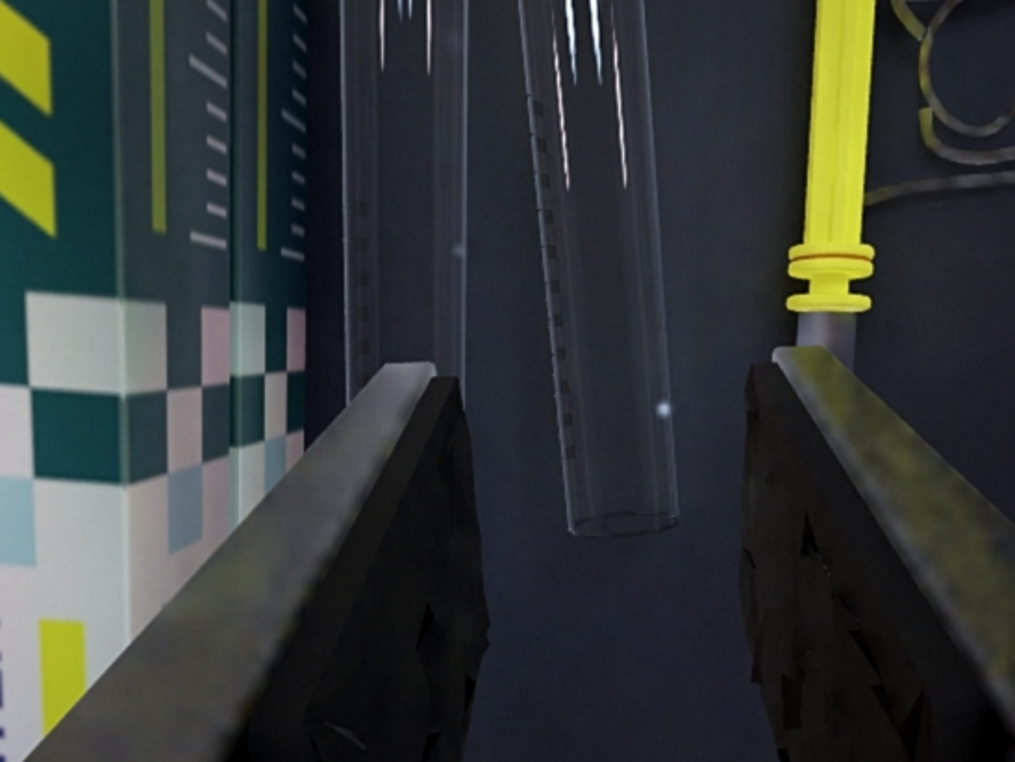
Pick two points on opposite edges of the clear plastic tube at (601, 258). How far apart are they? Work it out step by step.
True size: about 1.8 cm
Edge pixels: (543, 263), (661, 253)
Size in pixels = sqrt((661 - 543)^2 + (263 - 253)^2) = 118 px
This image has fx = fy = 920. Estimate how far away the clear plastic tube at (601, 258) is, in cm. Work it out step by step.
Depth = focal length * true size / size in pixels = 920 * 1.8 / 118 = 14.0 cm
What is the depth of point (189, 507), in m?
0.120
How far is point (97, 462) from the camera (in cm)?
10.3
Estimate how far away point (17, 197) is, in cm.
9.8
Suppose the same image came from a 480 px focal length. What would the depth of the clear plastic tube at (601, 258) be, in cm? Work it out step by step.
Depth = focal length * true size / size in pixels = 480 * 1.8 / 118 = 7.3 cm
